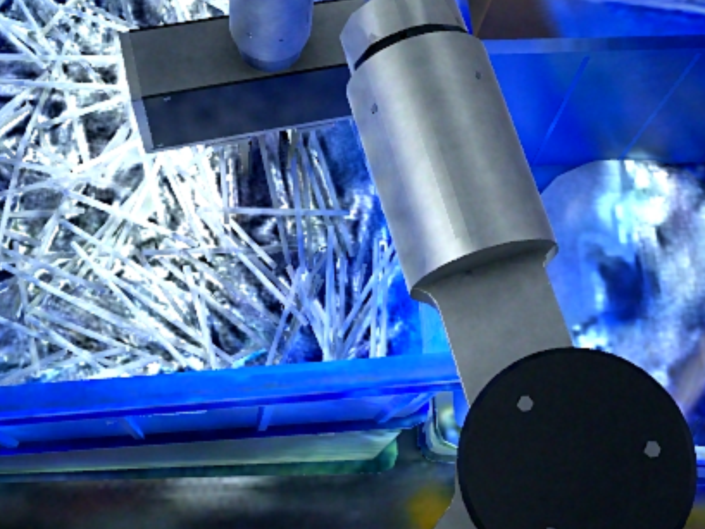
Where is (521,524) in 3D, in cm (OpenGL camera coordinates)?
(4.4, -6.7, -26.8)

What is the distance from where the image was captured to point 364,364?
0.564 m

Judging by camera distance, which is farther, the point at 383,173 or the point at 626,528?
the point at 383,173

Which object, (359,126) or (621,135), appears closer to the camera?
(359,126)

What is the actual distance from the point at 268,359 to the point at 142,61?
0.233 metres

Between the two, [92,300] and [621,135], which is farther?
[621,135]

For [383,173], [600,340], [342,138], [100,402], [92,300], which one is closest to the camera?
[383,173]

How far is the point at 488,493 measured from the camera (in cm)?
27.1

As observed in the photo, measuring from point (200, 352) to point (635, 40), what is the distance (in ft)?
2.018

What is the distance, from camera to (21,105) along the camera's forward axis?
2.675ft

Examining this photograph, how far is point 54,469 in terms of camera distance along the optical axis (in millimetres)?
963

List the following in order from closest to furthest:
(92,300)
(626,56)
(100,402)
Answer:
(100,402)
(92,300)
(626,56)

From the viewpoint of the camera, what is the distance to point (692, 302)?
1.272 metres

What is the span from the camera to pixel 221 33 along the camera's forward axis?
1.894 feet

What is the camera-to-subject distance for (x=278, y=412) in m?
0.722

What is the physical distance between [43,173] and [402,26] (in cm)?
47.1

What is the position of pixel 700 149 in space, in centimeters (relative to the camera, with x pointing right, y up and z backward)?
(44.7, 14.8, -131.6)

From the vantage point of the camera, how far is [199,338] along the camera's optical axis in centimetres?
70.4

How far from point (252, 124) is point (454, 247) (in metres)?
0.287

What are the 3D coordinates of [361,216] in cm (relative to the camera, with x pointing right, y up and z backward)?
(0.6, 3.5, -76.2)

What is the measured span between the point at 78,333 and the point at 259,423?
0.140 m

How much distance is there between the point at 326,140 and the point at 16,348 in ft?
0.874

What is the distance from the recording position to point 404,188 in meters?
0.385
